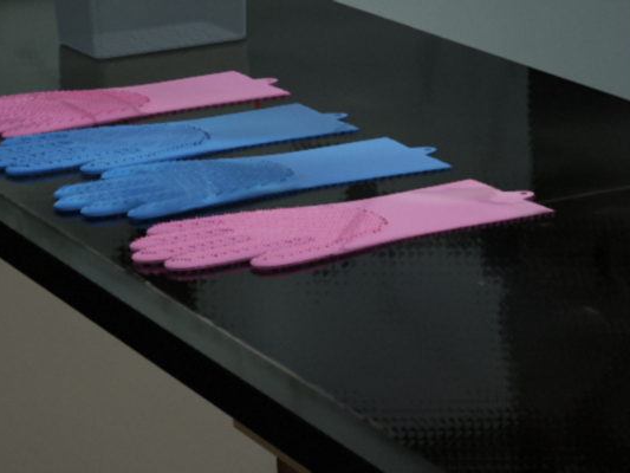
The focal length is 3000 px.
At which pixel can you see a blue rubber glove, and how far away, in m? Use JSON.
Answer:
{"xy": [233, 183], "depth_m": 2.441}

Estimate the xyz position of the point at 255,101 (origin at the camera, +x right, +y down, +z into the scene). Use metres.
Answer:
(-0.055, -0.126, 2.784)

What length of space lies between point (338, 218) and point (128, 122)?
45.1 centimetres

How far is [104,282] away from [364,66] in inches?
29.84

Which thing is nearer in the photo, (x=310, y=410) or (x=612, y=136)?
(x=310, y=410)

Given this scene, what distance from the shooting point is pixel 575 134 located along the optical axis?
2.59 meters

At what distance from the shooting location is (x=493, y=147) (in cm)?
255.8

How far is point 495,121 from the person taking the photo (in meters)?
2.65

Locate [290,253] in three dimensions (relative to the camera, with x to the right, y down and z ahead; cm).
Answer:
(-1.8, 1.3, 222.6)

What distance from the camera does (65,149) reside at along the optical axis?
2.59 m

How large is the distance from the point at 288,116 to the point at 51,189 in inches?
11.62

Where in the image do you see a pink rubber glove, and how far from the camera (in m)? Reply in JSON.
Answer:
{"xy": [354, 227], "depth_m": 2.292}

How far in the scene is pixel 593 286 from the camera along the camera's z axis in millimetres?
2131

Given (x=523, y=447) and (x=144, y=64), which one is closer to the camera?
(x=523, y=447)

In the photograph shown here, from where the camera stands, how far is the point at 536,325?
2.05m

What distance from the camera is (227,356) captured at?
6.602 ft

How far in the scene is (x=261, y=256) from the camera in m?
2.22

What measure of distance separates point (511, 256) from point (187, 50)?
0.88 meters

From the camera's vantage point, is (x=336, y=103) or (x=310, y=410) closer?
(x=310, y=410)
